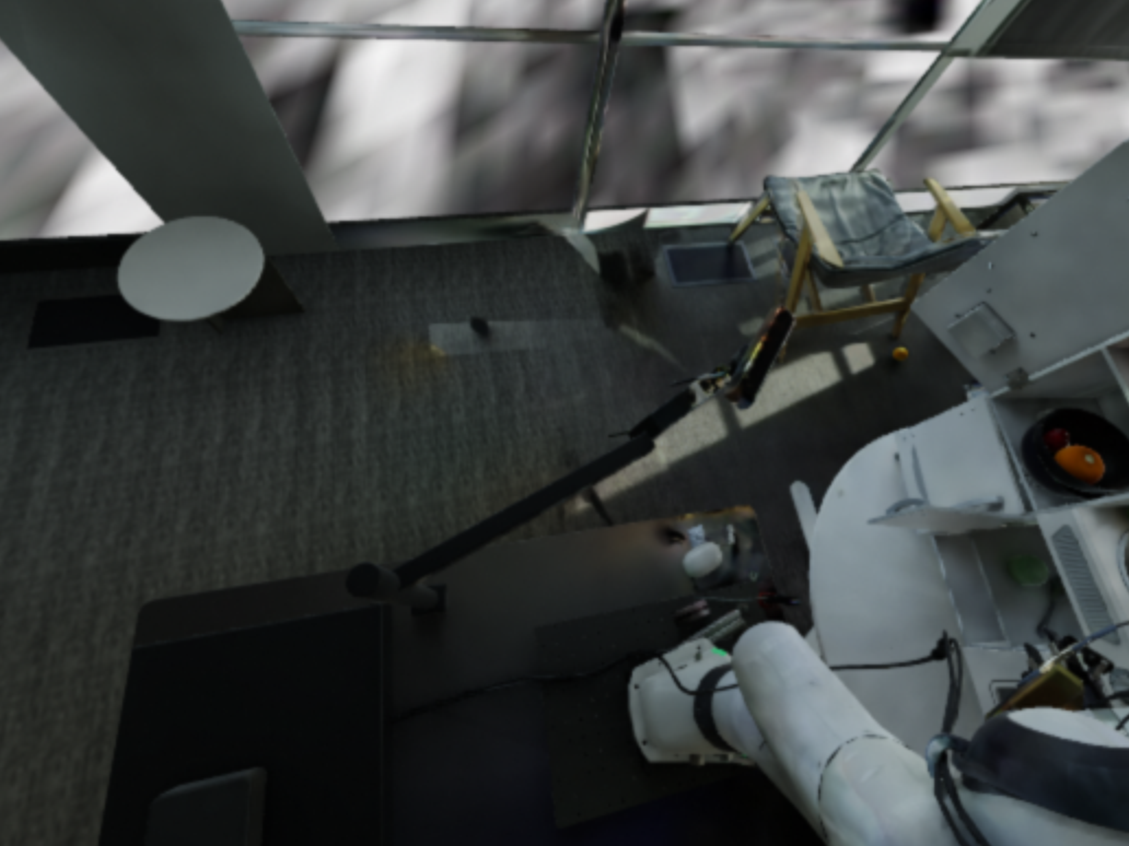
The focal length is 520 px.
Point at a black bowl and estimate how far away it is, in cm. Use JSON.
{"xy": [1033, 466], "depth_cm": 101.1}
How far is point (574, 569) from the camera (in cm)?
102.8
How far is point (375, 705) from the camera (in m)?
0.808
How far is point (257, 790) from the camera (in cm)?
71.7
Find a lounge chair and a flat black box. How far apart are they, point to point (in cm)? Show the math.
Lounge chair: at (867, 243), depth ≈ 224.7 cm
Flat black box: at (217, 827), depth ≈ 68.2 cm
Offset across the image ≈ 197.9 cm
Depth offset = 224.7 - 68.2 = 156.5 cm
Distance = sqrt(offset across the image^2 + depth offset^2) = sqrt(197.9^2 + 156.5^2) = 252.3 cm
